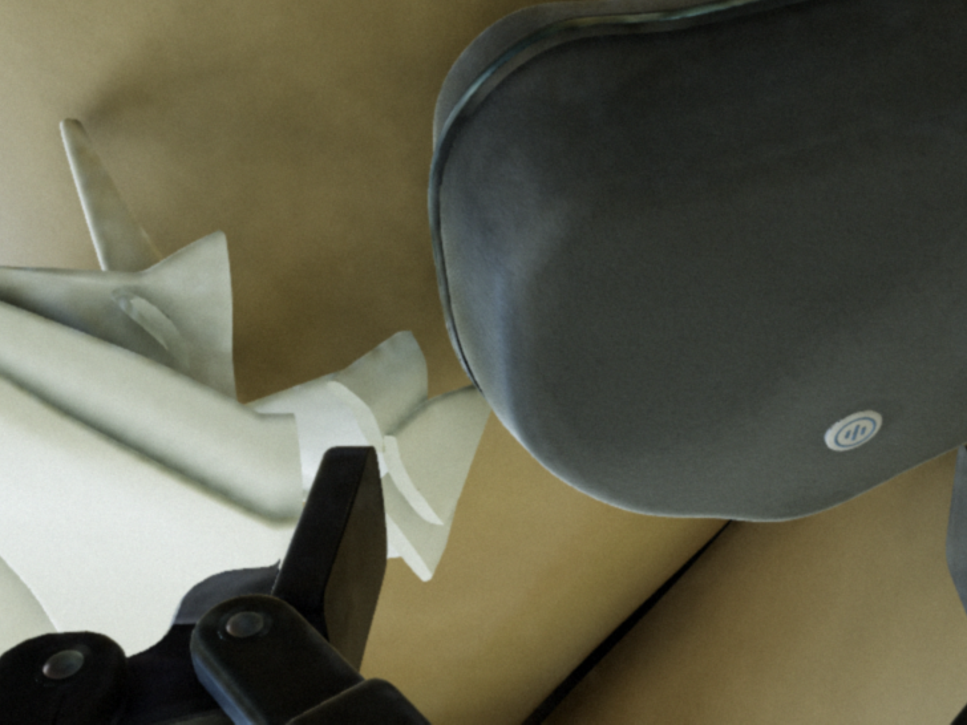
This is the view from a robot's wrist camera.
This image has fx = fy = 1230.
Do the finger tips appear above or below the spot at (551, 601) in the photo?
Above.
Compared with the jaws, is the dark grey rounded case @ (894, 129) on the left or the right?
Right.
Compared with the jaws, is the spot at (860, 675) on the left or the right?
Right.
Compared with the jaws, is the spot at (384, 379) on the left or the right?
Left.
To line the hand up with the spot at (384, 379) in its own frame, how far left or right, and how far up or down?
Left by 7.7 cm; down by 7.0 cm.
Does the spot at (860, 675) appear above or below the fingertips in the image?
Below.
